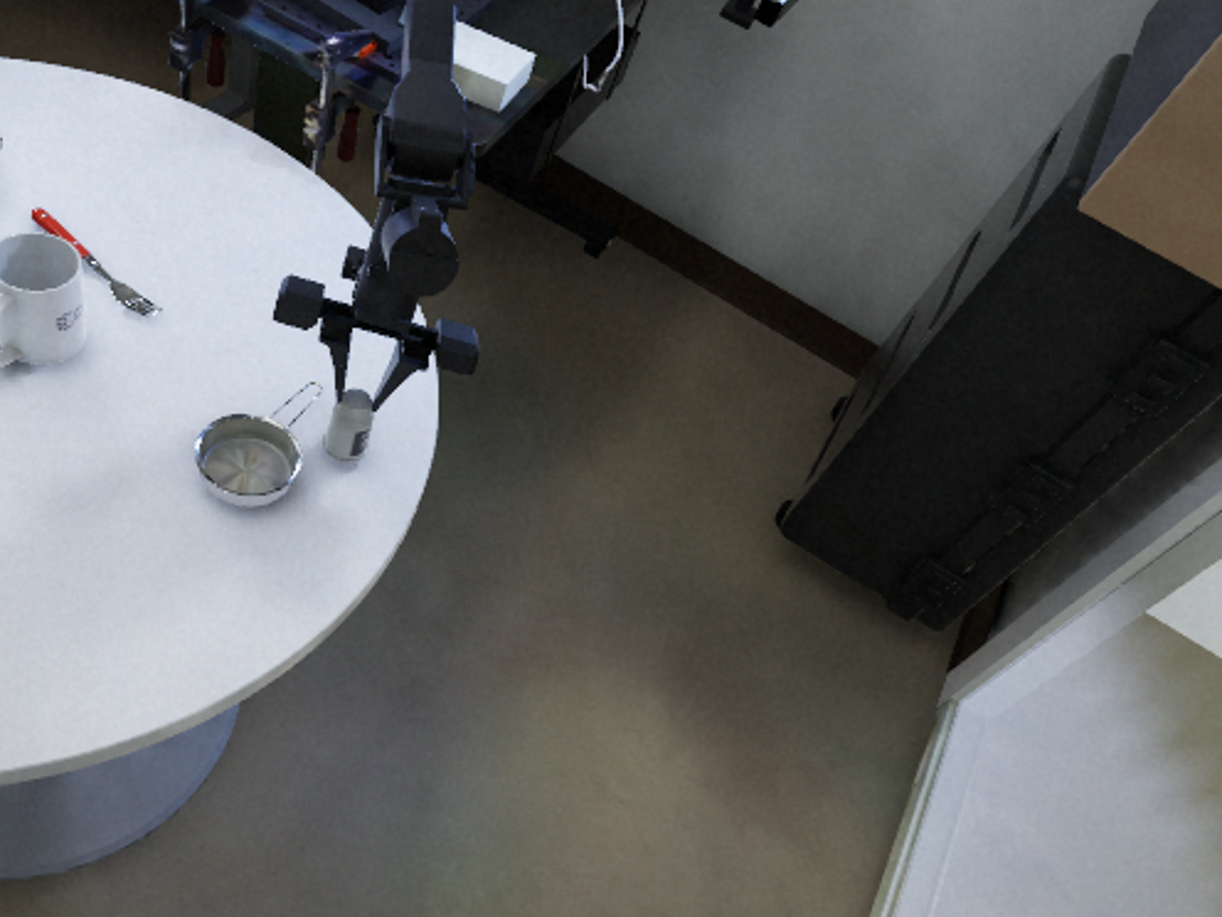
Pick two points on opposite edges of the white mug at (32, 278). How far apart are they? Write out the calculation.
True size ≈ 12.5 cm
Opposite edges: (32, 232), (32, 364)
Size in the image = 364 − 232 = 132 px
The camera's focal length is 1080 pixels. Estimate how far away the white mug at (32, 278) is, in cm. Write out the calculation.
Depth = focal length × true size / size in the image = 1080 × 12.5 / 132 = 102.3 cm
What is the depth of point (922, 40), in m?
2.04
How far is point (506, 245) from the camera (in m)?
2.51
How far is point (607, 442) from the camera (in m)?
2.21
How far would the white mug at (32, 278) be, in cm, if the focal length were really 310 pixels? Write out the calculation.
Depth = focal length × true size / size in the image = 310 × 12.5 / 132 = 29.4 cm
